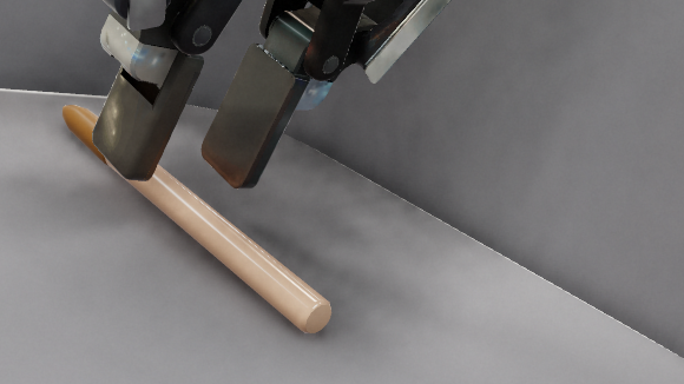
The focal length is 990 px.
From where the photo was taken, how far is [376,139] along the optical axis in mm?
410

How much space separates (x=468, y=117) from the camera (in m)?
0.397

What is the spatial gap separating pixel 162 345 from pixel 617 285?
0.670 feet

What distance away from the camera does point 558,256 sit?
1.222ft

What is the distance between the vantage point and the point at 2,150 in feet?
0.898

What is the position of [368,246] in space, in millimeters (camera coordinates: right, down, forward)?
(8, 17, 315)

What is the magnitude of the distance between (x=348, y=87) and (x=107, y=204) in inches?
6.69

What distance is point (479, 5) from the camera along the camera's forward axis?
0.399 m

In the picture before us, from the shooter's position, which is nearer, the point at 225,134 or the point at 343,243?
the point at 225,134

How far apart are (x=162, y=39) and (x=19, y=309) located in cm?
7.4

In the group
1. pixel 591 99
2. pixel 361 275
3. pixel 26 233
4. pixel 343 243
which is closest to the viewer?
pixel 26 233

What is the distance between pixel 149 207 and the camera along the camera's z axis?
274 mm

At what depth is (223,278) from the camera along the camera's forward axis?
248 mm

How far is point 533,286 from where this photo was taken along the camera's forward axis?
13.43 inches

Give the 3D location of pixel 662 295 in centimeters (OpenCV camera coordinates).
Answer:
(11.0, 3.6, 34.5)

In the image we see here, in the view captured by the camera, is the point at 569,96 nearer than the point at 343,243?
No

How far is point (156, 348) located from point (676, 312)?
206 millimetres
